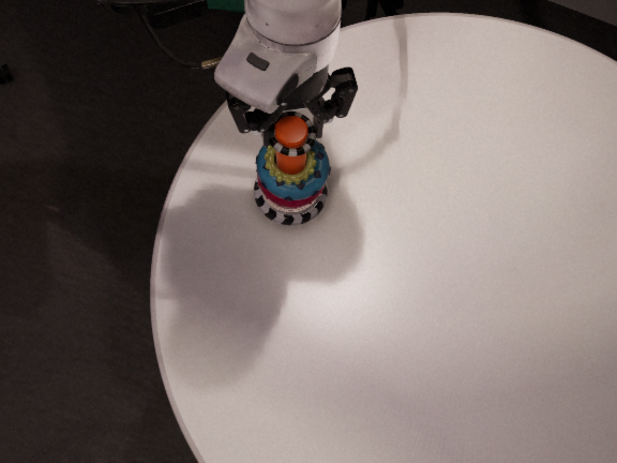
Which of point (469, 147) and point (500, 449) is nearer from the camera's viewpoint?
point (500, 449)

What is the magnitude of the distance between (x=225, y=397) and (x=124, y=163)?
147.2 cm

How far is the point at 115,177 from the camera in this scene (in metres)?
2.205

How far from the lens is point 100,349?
6.533 ft

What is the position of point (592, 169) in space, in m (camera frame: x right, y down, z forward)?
(0.438, -0.095, 1.051)

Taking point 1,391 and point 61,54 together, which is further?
point 61,54

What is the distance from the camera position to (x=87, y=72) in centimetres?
235.3

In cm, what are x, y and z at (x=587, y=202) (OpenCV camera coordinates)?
(42.0, -4.4, 102.9)

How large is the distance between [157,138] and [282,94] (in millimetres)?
1706

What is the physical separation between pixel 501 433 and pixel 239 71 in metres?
0.577

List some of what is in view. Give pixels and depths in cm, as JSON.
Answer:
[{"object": "blue ring", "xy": [284, 191], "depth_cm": 89.8}, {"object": "yellow-green ring", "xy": [310, 168], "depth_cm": 89.8}]

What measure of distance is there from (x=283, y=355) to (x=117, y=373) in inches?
46.50

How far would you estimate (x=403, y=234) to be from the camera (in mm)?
997

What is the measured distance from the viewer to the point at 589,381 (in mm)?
923

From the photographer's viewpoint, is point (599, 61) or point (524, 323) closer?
point (524, 323)

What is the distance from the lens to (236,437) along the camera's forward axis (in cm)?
88.0

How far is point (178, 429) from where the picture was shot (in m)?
1.914

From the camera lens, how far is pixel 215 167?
102.8 cm
